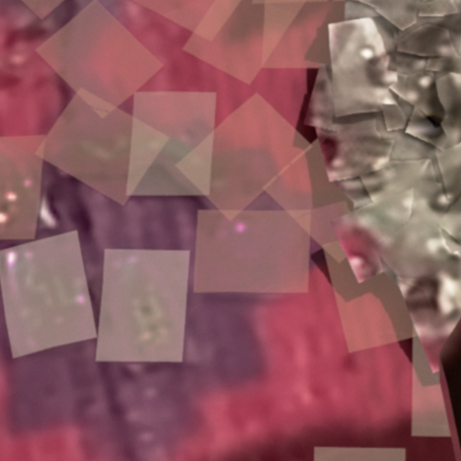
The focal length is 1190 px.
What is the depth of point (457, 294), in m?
0.272
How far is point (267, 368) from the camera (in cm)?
28.1
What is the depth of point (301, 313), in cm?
28.5
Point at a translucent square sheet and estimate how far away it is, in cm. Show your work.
Pixel: (180, 155)
Edges: (131, 140), (212, 147)
Size in the image = sqrt((212 - 131)^2 + (147 - 140)^2) = 81 px
Physical size ≈ 2.1 cm
Distance from the camera = focal length * physical size / size in the image = 1190 * 2.1 / 81 = 30.9 cm
